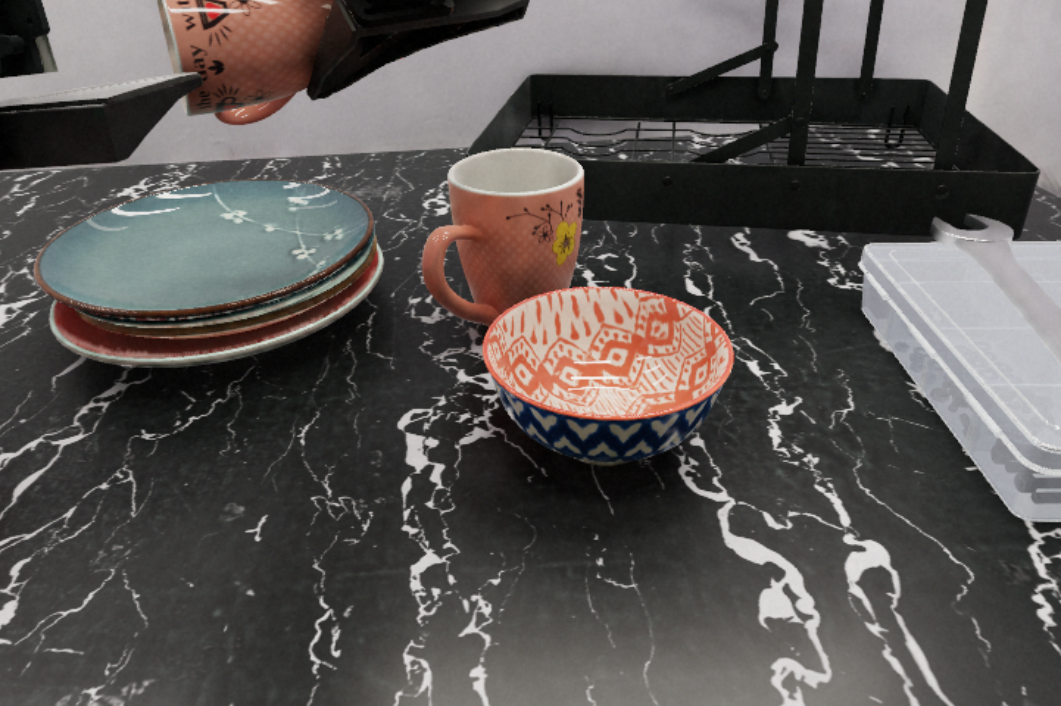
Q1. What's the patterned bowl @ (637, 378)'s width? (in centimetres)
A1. 10 centimetres.

